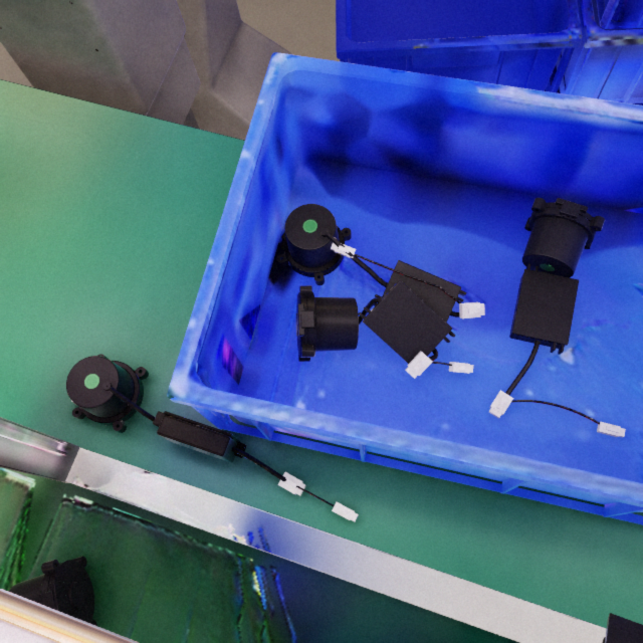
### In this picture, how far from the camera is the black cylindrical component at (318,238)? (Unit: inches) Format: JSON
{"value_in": 28.7}

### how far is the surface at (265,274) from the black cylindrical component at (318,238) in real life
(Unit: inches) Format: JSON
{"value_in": 3.2}

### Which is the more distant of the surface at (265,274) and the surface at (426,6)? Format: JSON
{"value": "surface at (426,6)"}

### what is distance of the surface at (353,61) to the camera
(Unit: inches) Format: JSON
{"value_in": 41.2}

